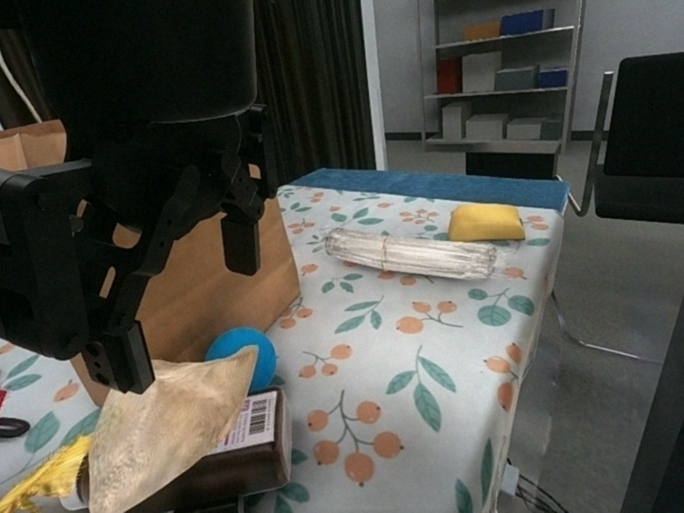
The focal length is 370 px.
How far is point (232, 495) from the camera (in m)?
0.245
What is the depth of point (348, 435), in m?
0.288
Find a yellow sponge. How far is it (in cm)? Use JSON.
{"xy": [507, 219], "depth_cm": 51.5}
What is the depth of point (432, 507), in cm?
23.5
